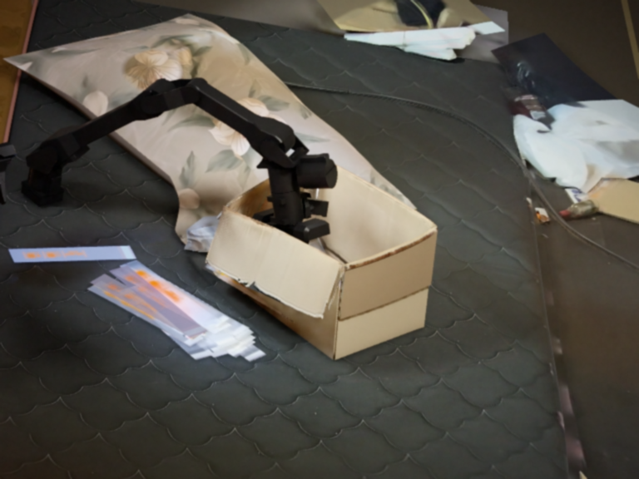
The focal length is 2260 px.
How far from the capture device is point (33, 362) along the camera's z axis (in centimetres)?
406.6

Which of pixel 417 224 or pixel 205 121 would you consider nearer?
pixel 417 224

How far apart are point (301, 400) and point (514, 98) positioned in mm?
1457

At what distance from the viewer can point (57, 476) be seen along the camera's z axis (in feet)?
12.481

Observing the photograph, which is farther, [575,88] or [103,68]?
[575,88]

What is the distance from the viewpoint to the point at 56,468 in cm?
382.3

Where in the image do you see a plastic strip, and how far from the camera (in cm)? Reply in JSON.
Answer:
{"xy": [79, 251], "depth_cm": 440.4}

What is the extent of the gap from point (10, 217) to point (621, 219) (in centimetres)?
142.8

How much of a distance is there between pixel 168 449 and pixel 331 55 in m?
1.674

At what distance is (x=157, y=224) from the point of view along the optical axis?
4.556 m

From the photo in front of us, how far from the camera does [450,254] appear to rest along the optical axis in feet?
15.416

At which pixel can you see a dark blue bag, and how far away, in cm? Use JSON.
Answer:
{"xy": [537, 53], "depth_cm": 557.6}

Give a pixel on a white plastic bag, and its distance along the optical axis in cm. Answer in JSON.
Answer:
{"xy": [592, 138], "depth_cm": 526.5}

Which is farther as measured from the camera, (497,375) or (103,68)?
(103,68)

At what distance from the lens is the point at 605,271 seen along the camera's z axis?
4872mm

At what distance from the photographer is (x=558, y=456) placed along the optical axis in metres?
4.162

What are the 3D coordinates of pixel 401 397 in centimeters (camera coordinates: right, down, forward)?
(15.3, 29.6, 422.3)

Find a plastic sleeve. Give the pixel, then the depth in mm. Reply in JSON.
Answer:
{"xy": [121, 288], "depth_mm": 4315}

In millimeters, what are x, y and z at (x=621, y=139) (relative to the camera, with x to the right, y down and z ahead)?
(709, -236, 5308)

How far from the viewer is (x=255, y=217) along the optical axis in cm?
438.4

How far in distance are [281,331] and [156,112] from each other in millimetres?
482
